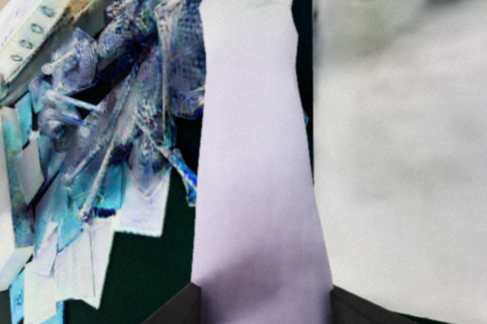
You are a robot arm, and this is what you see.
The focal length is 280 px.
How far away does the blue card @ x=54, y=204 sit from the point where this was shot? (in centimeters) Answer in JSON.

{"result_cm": 36.9}

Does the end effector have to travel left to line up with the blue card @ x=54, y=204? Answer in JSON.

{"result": true}

